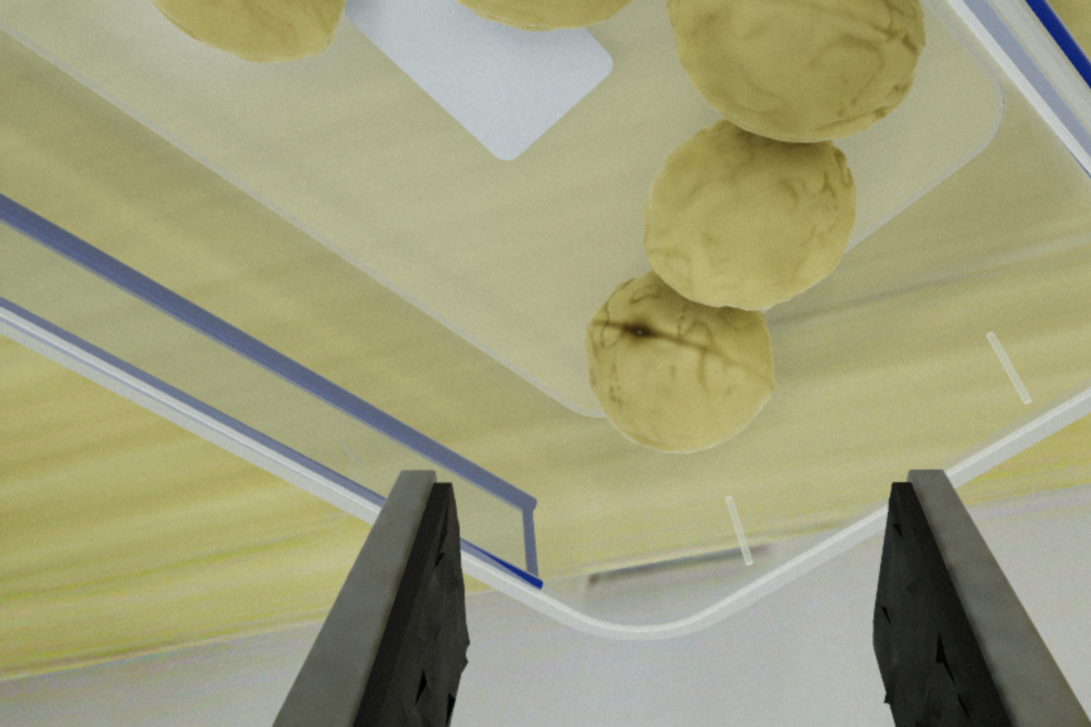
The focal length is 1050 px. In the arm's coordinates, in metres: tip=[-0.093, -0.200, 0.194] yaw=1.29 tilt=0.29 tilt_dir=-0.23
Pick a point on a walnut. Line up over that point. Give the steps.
Walnut: at (733, 191)
Where the gripper would land: (653, 114)
Error right in the picture ≈ 0.013 m
Error up in the picture ≈ 0.003 m
Picture right, in the arm's axes = (cos(yaw), sin(yaw)) = (cos(1.29), sin(1.29)) = (0.277, 0.961)
Picture up, in the arm's axes = (-sin(yaw), cos(yaw)) = (-0.961, 0.277)
Move = error right · picture right + error up · picture up = 0.013 · (0.277, 0.961) + 0.003 · (-0.961, 0.277) = (0.001, 0.013) m
Goal = tip + move = (-0.093, -0.200) + (0.001, 0.013) = (-0.092, -0.187) m
Length of the move = √(0.001² + 0.013²) = 0.013 m
Already lined up (within 0.02 m)? 0.013 < 0.02, so yes
